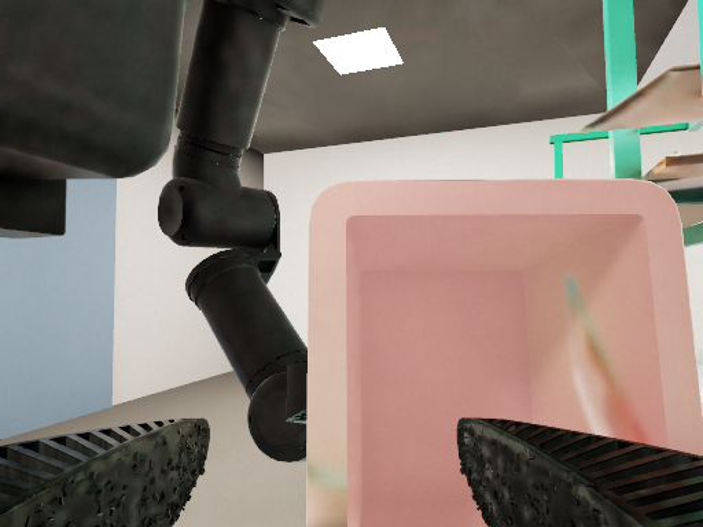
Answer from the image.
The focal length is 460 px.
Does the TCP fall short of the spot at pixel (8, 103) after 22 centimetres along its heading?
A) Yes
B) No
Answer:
B)
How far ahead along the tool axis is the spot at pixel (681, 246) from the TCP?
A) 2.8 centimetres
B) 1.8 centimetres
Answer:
A)
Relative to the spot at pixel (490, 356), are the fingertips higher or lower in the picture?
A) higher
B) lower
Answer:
B)
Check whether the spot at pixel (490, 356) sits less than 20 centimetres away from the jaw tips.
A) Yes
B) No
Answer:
A)
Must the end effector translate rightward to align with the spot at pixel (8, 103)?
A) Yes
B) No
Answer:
B)
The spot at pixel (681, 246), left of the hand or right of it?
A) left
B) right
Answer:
B)
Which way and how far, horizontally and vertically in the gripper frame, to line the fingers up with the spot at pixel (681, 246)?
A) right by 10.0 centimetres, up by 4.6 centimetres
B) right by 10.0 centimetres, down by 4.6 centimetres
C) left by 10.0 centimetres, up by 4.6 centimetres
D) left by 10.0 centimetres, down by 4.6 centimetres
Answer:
A)
